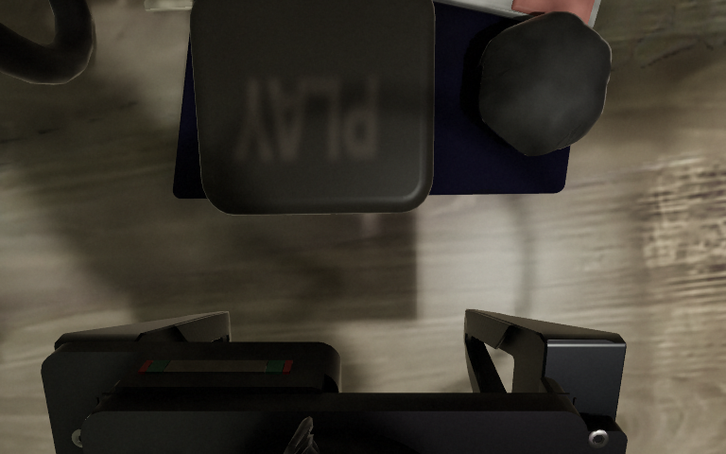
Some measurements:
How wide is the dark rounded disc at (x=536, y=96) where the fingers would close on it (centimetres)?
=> about 4.9 cm
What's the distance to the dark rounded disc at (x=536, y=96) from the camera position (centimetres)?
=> about 18.3 cm
